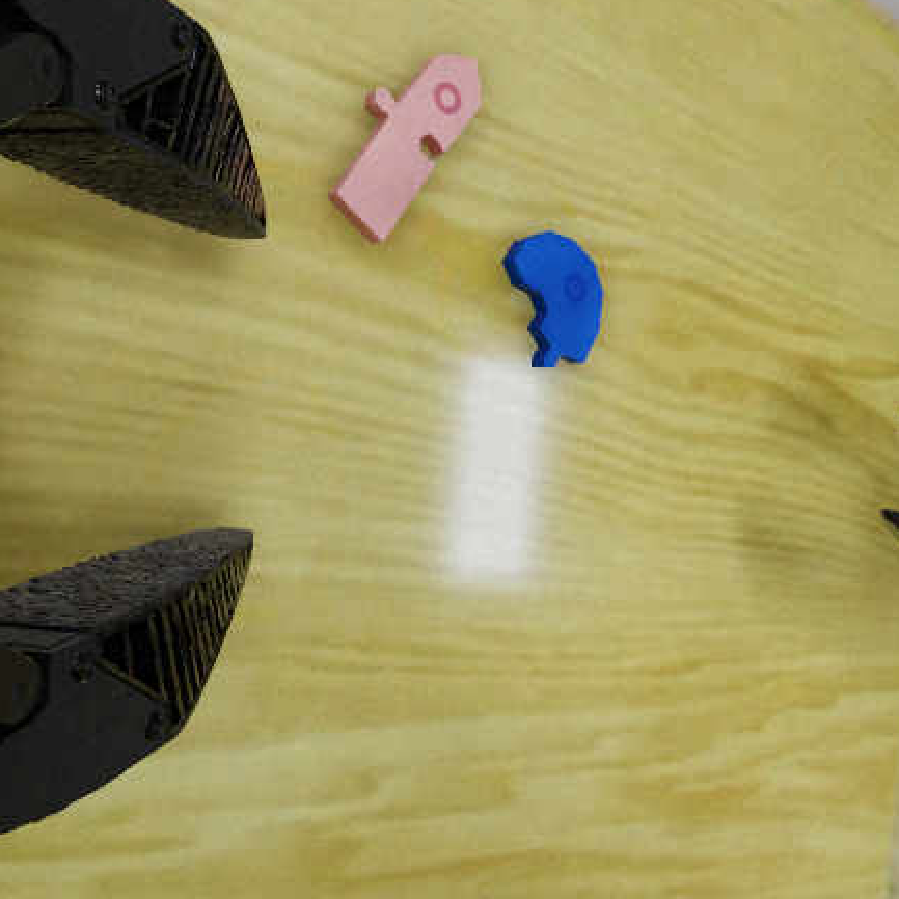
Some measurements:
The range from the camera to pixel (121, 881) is 22.9 cm.
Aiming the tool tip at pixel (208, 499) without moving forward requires 2.9 cm to the left and 3.2 cm down.
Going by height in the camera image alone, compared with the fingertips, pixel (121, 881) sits lower.
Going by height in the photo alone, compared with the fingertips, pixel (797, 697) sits lower.
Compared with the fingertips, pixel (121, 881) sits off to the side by 4.7 cm to the left.
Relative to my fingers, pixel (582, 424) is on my right.
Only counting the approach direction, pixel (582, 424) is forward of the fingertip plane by 12.7 cm.
